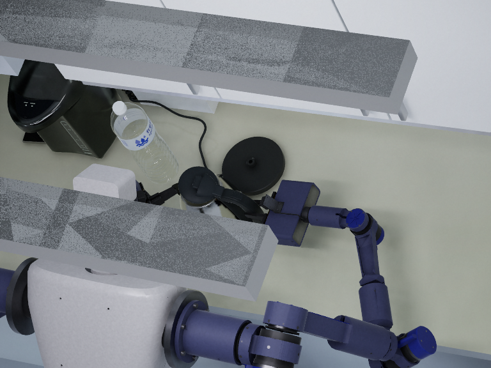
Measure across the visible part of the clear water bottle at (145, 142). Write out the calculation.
Actual size ≈ 8.1 cm
Edge pixels: (130, 153), (158, 134)
Apparent size = √((158 − 130)² + (153 − 134)²) = 34 px
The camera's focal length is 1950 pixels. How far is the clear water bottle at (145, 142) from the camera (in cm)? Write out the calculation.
Distance = focal length × actual size / apparent size = 1950 × 8.1 / 34 = 464.6 cm
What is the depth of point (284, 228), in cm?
442.6
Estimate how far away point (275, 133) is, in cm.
480.0
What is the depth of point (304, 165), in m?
4.726
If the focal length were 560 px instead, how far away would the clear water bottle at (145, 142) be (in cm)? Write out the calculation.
Distance = focal length × actual size / apparent size = 560 × 8.1 / 34 = 133.4 cm
